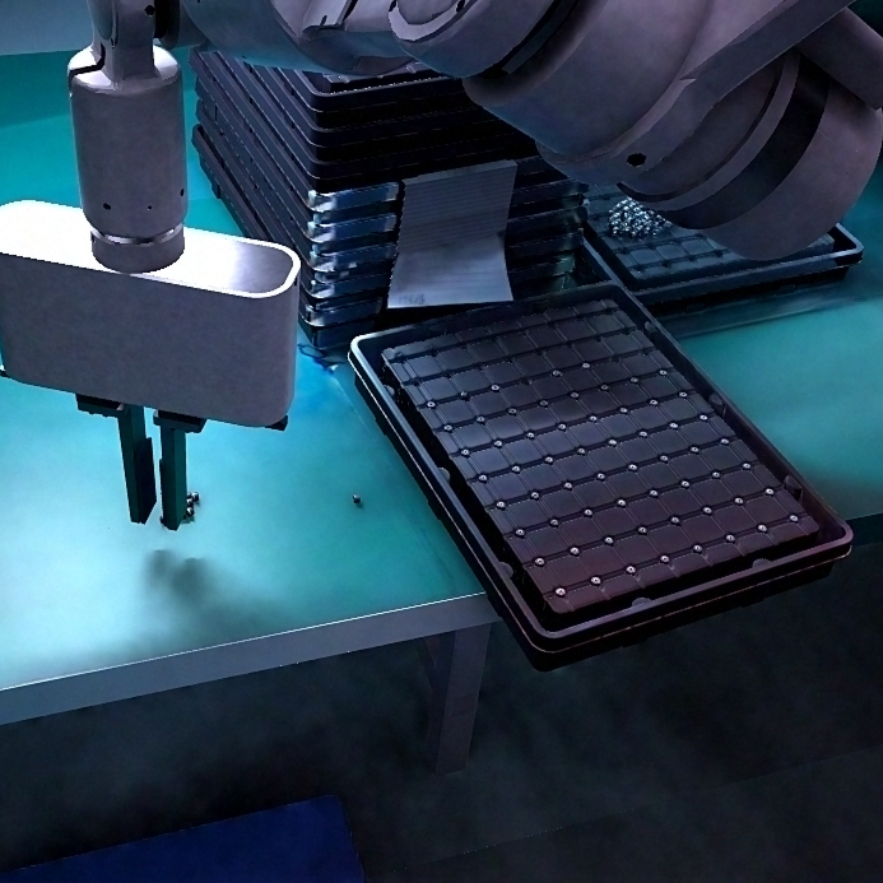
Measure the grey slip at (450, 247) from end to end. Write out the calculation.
True size ≈ 9.7 cm
Opposite edges: (449, 304), (453, 169)
Size in the image = √((453 - 449)² + (304 - 169)²) = 135 px
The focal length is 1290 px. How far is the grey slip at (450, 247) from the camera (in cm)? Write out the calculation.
Depth = focal length × true size / size in the image = 1290 × 9.7 / 135 = 92.7 cm
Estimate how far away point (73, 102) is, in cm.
58.3
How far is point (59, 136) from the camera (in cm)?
114.3
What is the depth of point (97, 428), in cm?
86.2
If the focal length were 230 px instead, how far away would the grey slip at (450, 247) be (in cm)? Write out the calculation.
Depth = focal length × true size / size in the image = 230 × 9.7 / 135 = 16.5 cm
